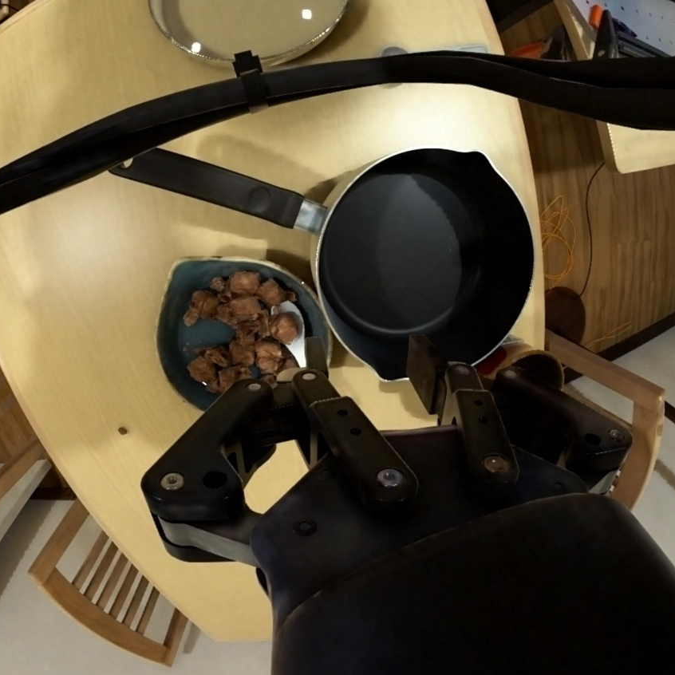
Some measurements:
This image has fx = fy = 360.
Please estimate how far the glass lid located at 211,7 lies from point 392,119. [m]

0.210 metres

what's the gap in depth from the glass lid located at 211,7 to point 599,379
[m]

0.320 metres

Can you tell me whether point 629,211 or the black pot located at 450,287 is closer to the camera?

The black pot located at 450,287

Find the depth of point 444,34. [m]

0.288 metres

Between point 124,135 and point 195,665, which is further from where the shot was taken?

Point 195,665

